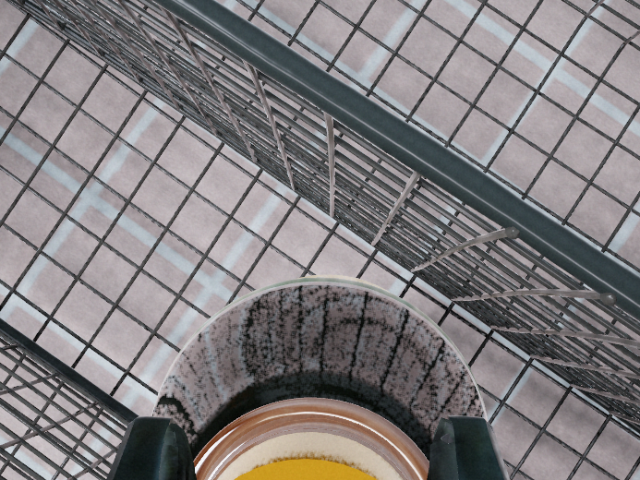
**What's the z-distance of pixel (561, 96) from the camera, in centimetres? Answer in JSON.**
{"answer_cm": 30.3}

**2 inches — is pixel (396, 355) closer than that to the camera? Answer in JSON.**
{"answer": false}

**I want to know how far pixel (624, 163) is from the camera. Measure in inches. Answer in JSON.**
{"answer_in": 11.9}

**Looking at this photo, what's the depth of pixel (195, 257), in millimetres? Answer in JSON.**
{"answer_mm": 306}

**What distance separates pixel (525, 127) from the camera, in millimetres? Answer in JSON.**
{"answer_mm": 303}

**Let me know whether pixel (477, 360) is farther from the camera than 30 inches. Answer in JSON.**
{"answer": false}

